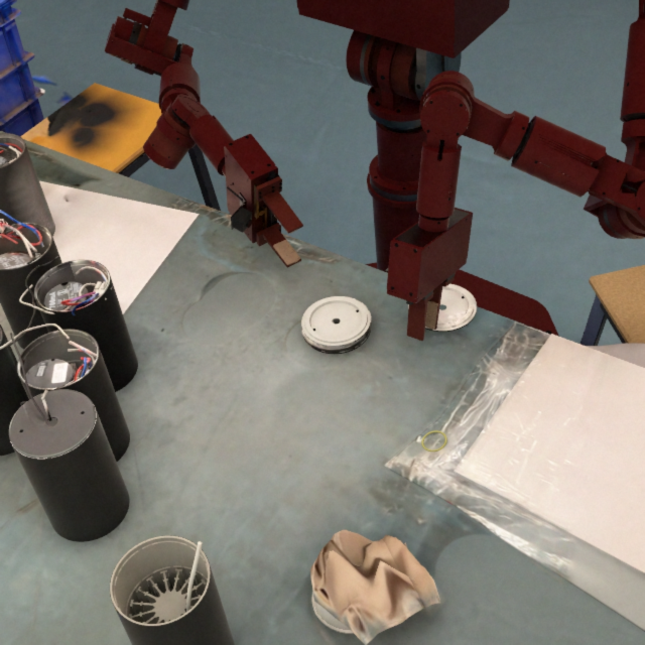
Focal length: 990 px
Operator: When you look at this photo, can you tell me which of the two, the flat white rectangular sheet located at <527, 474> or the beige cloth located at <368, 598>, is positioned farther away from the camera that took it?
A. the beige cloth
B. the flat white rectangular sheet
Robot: B
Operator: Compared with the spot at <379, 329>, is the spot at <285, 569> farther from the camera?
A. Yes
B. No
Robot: B
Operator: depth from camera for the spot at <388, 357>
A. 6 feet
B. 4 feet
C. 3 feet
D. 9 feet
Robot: B
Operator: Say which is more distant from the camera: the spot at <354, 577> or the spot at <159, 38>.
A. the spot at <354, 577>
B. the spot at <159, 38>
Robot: B
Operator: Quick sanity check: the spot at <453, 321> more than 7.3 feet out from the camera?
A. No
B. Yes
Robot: A
